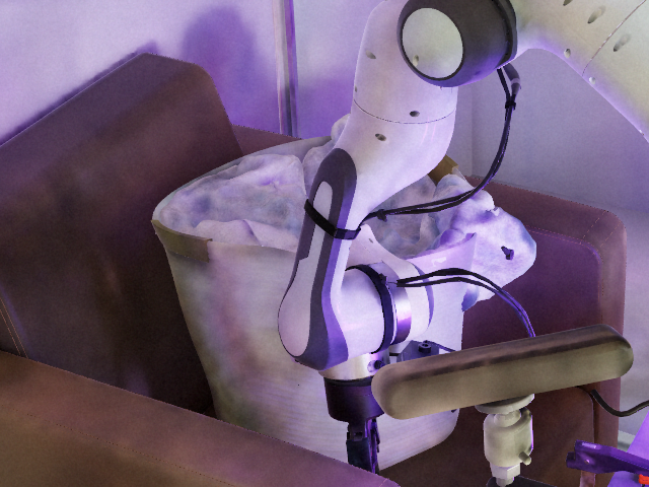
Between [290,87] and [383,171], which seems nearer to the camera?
[383,171]

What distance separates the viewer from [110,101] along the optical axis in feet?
7.544

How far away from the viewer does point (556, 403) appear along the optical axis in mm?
2304

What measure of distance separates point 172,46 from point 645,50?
1.213 meters

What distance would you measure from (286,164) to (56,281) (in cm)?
36.5

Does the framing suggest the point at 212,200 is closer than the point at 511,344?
No

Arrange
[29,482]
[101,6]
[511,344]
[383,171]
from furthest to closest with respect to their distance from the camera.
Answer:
[101,6], [29,482], [383,171], [511,344]

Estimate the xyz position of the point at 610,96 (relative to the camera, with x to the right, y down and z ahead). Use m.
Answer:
(0.266, -0.136, 1.497)

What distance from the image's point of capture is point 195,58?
2604 millimetres

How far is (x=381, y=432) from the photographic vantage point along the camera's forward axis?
2109 mm

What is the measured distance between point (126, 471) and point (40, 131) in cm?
57.0

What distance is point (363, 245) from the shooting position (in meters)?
1.843

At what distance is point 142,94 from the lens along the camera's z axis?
2.316m

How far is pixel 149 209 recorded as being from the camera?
2244mm

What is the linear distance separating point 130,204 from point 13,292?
246 millimetres

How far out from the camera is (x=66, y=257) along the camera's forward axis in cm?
211.2

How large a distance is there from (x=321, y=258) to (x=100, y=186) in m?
0.560

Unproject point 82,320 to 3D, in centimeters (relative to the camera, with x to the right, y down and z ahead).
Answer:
(-32.0, 10.1, 212.7)

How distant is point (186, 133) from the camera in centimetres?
233.2

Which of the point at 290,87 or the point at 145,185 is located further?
the point at 290,87

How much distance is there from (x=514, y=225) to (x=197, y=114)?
0.540 meters

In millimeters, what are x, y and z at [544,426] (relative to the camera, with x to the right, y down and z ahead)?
(308, 256, 2259)

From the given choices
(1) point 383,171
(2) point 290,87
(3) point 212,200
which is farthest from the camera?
(2) point 290,87
